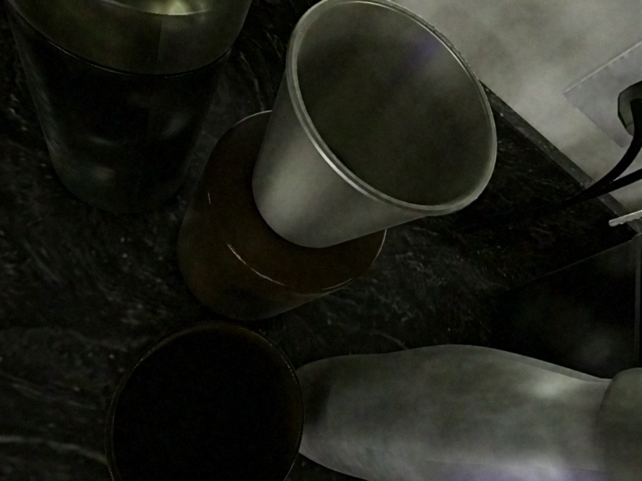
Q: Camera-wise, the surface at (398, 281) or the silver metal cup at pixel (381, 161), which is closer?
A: The silver metal cup at pixel (381, 161).
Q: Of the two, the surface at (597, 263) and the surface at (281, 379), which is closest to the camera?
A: The surface at (281, 379).
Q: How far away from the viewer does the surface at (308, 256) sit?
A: 212mm.
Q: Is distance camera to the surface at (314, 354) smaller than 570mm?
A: Yes.
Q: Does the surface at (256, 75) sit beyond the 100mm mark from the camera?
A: Yes.
